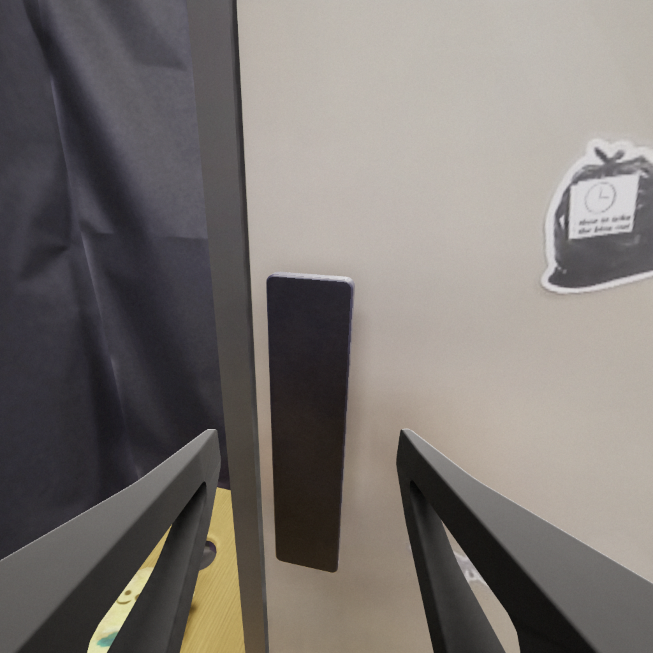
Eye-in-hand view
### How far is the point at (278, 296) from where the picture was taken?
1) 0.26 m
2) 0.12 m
2

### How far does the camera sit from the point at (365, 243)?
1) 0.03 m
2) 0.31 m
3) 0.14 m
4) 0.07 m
3

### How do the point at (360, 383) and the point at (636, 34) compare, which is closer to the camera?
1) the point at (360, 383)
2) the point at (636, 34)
2

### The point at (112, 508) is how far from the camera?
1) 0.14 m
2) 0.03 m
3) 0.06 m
3

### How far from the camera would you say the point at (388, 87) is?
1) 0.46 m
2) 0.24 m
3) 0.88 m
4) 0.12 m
4

